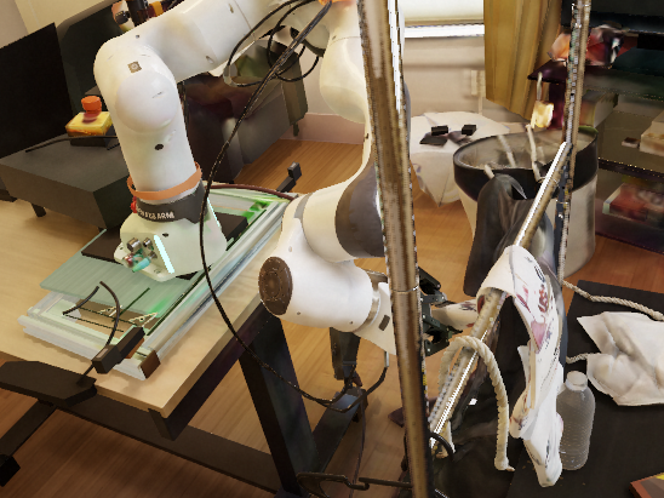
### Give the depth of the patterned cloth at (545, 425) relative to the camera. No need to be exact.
about 38 inches

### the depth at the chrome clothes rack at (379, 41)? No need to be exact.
about 16 inches

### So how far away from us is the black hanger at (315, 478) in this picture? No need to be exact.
about 34 inches

